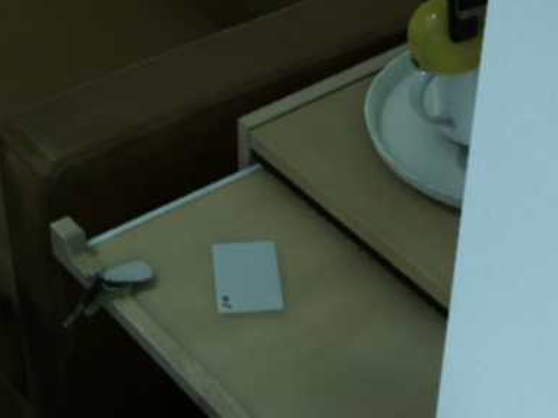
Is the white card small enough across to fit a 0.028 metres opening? nope
